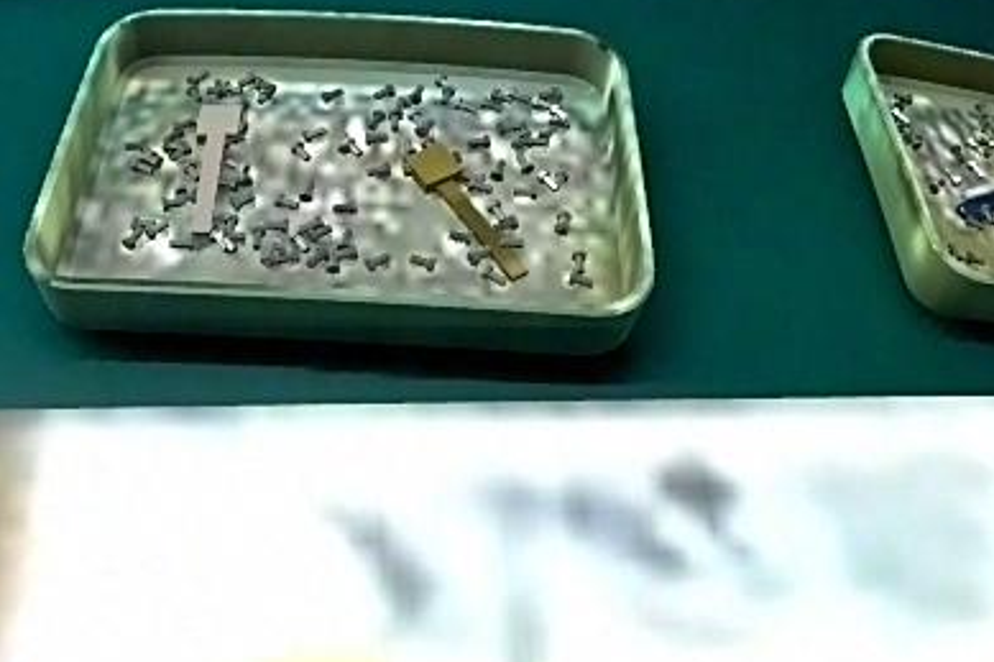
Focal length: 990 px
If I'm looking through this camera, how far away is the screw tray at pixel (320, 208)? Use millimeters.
151 mm
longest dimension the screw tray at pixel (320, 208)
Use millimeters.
93 mm
